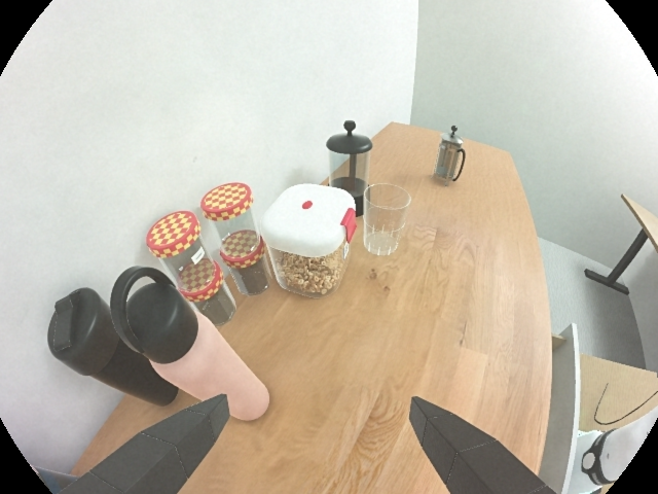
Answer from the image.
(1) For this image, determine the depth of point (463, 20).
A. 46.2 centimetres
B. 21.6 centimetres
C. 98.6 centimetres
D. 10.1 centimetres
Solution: C
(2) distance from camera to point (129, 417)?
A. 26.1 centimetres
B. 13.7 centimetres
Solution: A
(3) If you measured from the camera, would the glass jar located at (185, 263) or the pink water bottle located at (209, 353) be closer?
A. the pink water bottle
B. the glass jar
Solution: A
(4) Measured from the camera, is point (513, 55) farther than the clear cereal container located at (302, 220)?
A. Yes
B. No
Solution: A
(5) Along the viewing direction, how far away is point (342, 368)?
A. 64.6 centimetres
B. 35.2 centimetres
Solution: B
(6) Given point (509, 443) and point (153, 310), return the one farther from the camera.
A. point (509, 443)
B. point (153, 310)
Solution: A
